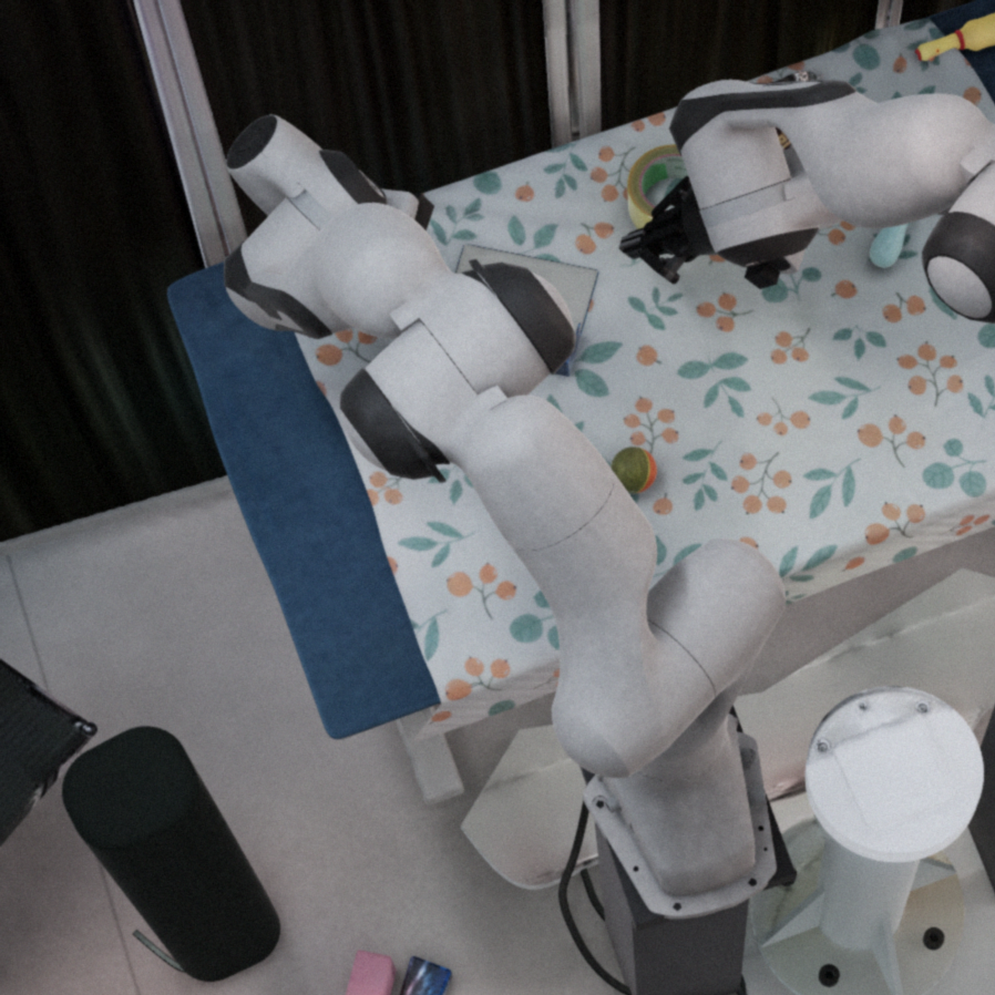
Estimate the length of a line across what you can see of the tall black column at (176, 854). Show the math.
Real size ~ 14.4 cm
Edges: (119, 887), (228, 825)
Size in pixels = sqrt((228 - 119)**2 + (887 - 825)**2) = 125 px
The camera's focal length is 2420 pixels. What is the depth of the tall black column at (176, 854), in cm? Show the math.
Distance from the camera = focal length * real size / size in pixels = 2420 * 14.4 / 125 = 278.8 cm
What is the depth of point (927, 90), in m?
2.83
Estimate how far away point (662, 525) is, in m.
2.63
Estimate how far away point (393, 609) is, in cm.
260.5
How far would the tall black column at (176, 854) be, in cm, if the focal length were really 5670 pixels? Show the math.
Distance from the camera = focal length * real size / size in pixels = 5670 * 14.4 / 125 = 653.2 cm
